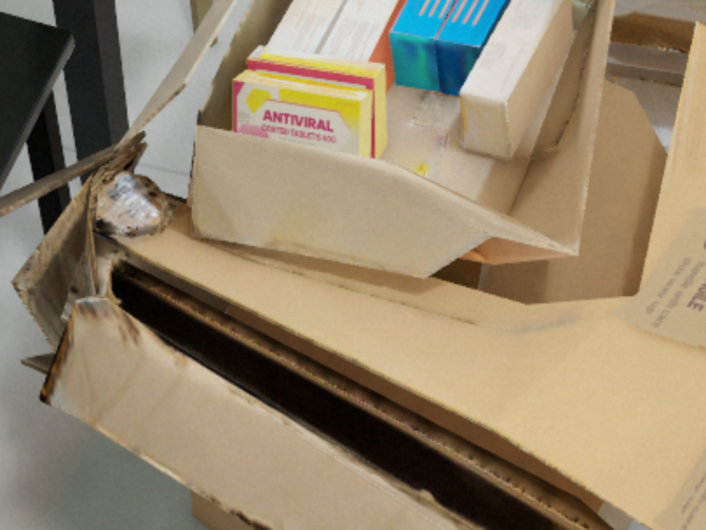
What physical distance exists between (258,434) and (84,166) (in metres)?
0.269

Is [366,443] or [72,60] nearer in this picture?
[366,443]

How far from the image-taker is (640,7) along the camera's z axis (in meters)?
2.027

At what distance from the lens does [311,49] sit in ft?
4.814

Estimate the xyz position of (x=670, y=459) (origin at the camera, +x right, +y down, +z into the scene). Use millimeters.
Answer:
(210, 129, 1253)

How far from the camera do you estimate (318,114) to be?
55.61 inches

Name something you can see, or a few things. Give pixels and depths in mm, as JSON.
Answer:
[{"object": "white medicine box", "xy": [520, 42], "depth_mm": 1444}, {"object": "blue medicine box", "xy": [436, 0], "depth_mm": 1494}, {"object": "yellow medicine box", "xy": [335, 74], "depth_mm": 1421}]

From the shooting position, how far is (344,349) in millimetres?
1321

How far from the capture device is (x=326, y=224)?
135.2 centimetres

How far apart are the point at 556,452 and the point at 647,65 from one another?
0.922m

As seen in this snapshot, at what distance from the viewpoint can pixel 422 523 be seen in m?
1.301

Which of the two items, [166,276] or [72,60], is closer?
[166,276]

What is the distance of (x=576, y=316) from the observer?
1355mm

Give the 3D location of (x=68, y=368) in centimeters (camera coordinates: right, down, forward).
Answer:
(-21.3, 7.8, 141.6)

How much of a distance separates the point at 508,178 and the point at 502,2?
5.94 inches

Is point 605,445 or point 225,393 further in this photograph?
point 225,393

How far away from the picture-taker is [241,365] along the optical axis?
1.379 metres

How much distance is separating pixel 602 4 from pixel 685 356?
0.310 metres
